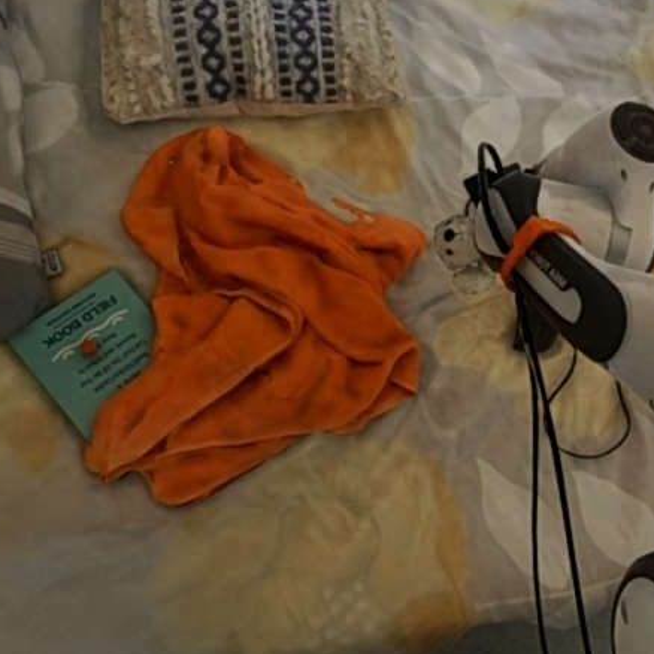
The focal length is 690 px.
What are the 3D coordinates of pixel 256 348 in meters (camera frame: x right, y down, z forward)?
(-0.092, 0.027, 0.958)

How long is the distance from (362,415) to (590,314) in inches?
20.60

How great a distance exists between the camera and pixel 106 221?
41.65 inches

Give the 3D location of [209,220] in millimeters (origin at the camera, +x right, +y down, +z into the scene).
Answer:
(-163, -153, 999)

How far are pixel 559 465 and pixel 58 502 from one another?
639 mm

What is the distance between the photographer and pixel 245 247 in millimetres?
989

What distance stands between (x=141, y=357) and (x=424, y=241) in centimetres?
45.2

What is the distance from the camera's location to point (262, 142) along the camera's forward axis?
1126mm

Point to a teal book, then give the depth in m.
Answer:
(100,321), 0.991 m

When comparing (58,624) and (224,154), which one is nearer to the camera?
(58,624)

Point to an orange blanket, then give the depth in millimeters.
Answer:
(296,363), 968 millimeters

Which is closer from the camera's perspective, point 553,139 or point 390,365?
point 390,365

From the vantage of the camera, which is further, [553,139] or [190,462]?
[553,139]

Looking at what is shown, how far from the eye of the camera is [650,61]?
125.2cm

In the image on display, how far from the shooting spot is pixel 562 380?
1041mm

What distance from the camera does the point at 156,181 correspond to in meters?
1.08

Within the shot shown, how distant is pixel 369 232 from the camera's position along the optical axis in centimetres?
105.8

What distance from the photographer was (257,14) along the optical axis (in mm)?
1066

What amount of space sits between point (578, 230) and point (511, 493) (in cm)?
49.0
